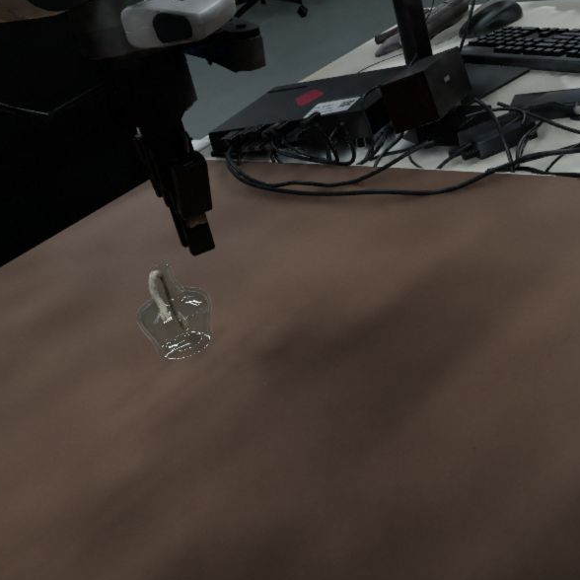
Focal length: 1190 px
Q: Less than 300 centimetres from the camera: is that where the spot at pixel [23, 213] is?
(A) Yes
(B) No
A: (A) Yes
Q: Along the viewing direction, how far away is the black box near [478, 137]?
(A) 152 centimetres
(B) 245 centimetres
A: (A) 152 centimetres
Q: Is distance camera to the keyboard near [539, 52] smaller than 360 centimetres?
(A) Yes
(B) No
A: (A) Yes
Q: how far away is the black box near [478, 137] from the spot at pixel [561, 323]
(A) 72 centimetres
(B) 50 centimetres
A: (B) 50 centimetres
Q: At what distance from the camera does the clear container near [175, 324] appear?
(A) 184 centimetres
(B) 118 centimetres
A: (B) 118 centimetres
Q: What depth does the camera see the spot at pixel [561, 323] at?
(A) 39 centimetres
(B) 65 centimetres
(C) 108 centimetres
A: (C) 108 centimetres
Q: Estimate the camera's range to the spot at pixel [193, 237].
(A) 178 centimetres
(B) 36 centimetres
(C) 105 centimetres
(D) 62 centimetres
A: (C) 105 centimetres
